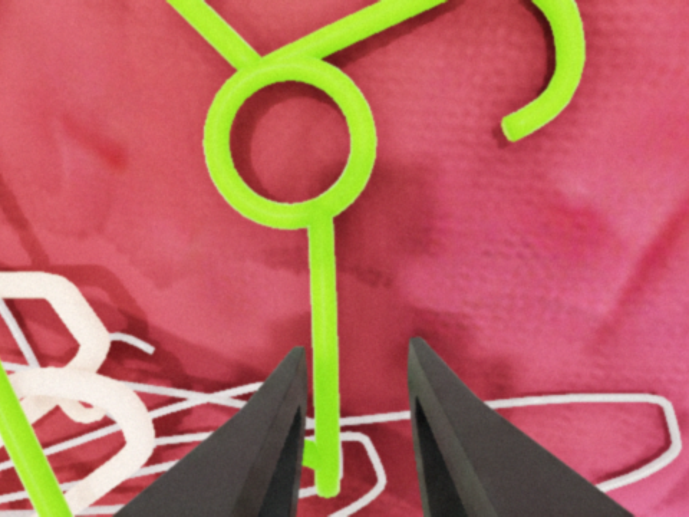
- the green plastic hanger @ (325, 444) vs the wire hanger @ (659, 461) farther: the wire hanger
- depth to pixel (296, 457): 97 mm
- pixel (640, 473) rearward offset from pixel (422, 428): 56 mm
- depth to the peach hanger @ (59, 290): 136 mm
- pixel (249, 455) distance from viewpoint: 64 mm
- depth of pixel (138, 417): 134 mm
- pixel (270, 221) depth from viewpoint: 122 mm
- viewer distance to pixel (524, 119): 120 mm
